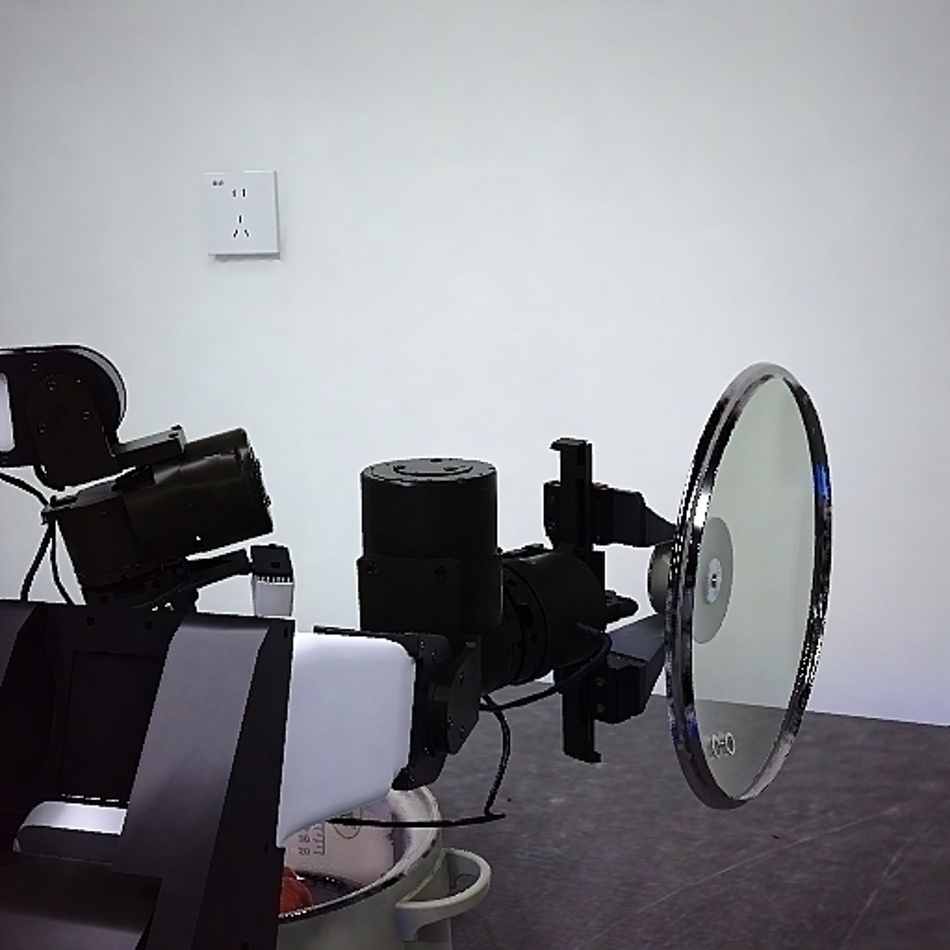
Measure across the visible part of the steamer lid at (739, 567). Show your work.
Real span ≈ 22.4 cm
Opposite edges: (728, 810), (749, 367)
Span in pixels = √((749 − 728)² + (810 − 367)²) = 443 px
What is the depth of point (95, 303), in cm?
151.1
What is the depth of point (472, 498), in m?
0.576
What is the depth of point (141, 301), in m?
1.488
